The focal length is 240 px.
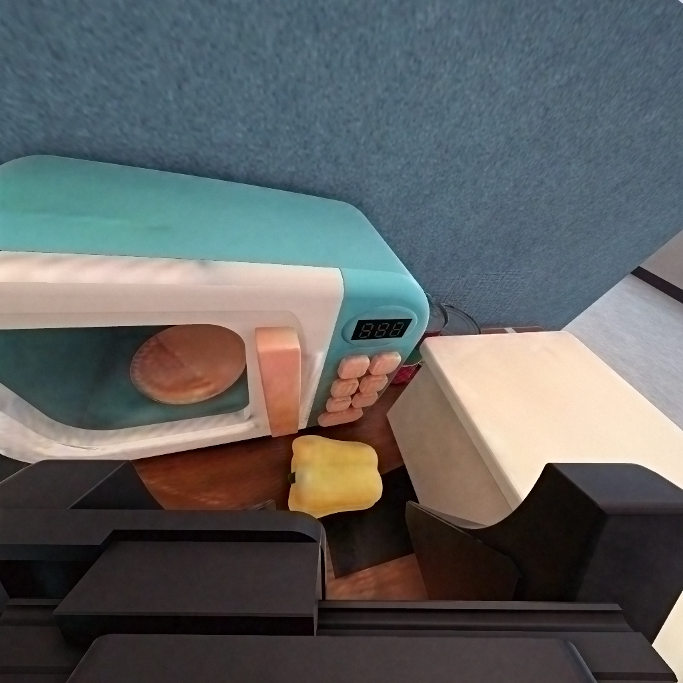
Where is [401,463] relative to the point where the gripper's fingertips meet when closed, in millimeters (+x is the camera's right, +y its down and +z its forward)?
(50, 7, 65)

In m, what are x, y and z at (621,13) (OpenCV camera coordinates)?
(0.166, -0.195, 0.145)

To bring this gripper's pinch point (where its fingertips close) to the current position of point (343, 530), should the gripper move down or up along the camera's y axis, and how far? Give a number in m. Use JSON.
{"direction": "down", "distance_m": 0.034}

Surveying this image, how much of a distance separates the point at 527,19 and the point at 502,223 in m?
0.131

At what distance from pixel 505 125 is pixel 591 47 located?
54 mm

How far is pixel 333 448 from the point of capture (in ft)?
0.528

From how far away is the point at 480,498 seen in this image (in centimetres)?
13.2

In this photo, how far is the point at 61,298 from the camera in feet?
0.239

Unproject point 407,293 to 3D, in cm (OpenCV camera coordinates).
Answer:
(3.2, -2.3, 11.6)

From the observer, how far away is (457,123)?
166mm

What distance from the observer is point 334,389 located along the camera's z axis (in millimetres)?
156

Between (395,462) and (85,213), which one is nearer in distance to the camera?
(85,213)

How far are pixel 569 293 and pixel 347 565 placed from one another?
1.470 feet

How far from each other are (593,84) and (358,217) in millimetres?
191

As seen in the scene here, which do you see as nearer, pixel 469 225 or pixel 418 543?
pixel 418 543

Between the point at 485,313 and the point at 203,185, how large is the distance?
35.4 centimetres

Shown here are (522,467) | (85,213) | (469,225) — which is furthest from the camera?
(469,225)

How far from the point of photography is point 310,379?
0.478 feet

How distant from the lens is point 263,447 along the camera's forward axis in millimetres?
191

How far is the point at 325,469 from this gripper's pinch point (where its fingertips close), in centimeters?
2.1

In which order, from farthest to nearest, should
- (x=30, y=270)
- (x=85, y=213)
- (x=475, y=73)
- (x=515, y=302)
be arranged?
(x=515, y=302)
(x=475, y=73)
(x=85, y=213)
(x=30, y=270)

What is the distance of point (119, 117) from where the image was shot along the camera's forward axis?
12.6 cm

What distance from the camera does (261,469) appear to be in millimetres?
181

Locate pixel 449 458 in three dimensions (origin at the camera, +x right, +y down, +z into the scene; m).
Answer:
(0.068, 0.074, 0.153)

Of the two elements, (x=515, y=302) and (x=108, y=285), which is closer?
(x=108, y=285)

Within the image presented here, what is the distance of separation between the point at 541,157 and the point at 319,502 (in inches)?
11.97

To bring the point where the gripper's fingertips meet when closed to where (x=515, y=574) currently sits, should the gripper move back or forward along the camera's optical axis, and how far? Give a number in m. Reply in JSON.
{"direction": "back", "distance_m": 0.084}
